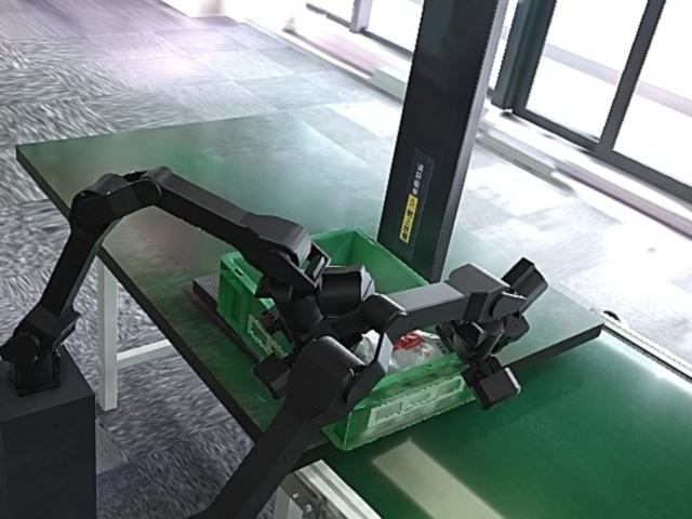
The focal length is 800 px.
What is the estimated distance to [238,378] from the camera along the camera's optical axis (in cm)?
132.7

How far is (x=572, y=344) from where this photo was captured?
161.0cm

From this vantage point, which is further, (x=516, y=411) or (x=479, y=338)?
(x=516, y=411)

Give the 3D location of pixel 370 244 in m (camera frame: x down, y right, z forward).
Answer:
(-0.027, 0.045, 1.479)

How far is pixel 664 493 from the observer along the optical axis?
1.368 m

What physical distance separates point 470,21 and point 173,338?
741 millimetres

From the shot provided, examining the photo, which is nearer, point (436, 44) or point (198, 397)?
point (436, 44)

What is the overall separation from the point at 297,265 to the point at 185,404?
1.542 meters

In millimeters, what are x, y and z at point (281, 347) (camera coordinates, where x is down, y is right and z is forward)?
(140, -102, 1271)

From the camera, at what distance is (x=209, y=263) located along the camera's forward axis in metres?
1.618

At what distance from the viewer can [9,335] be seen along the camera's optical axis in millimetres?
2559

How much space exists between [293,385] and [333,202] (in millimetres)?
1082

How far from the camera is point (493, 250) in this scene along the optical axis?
1.847m

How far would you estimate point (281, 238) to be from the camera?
3.265 feet

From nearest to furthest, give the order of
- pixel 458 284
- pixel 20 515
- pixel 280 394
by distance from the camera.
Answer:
1. pixel 458 284
2. pixel 280 394
3. pixel 20 515

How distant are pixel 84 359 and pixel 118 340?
141 mm

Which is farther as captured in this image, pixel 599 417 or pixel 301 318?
pixel 599 417

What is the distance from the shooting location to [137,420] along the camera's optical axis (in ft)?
7.652

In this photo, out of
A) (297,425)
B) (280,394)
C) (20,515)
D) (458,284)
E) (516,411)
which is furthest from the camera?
(516,411)

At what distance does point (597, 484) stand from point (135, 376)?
1.562m

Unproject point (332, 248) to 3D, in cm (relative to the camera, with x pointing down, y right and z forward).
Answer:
(-2.1, -2.5, 150.0)

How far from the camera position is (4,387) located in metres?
1.231

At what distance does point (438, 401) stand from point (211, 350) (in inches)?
15.75
